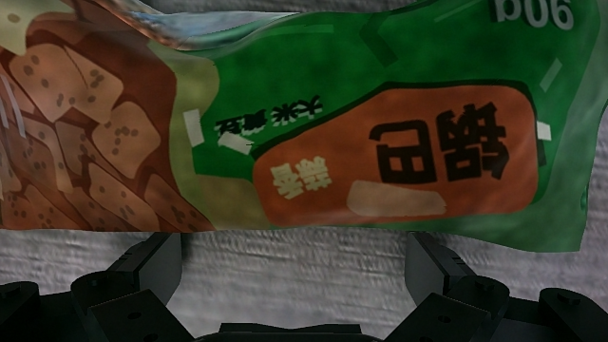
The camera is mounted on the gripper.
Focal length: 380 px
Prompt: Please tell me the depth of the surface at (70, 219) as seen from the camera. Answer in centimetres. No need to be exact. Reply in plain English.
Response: The camera sees the surface at (70, 219) at a depth of 12 cm.

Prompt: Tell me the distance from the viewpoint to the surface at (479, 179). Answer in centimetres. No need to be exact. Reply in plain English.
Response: Relative to the camera, the surface at (479, 179) sits at a depth of 9 cm.

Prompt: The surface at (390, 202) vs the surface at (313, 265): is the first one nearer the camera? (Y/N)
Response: Y

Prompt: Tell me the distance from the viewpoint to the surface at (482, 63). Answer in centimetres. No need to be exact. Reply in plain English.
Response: Along the camera's viewing axis, the surface at (482, 63) is 9 cm out.

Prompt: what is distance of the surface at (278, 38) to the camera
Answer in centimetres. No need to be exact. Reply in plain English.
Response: The surface at (278, 38) has a depth from the camera of 10 cm.

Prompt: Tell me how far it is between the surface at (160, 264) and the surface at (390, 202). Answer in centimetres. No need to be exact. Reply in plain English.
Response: Measured point to point, the surface at (160, 264) and the surface at (390, 202) are 8 cm apart.

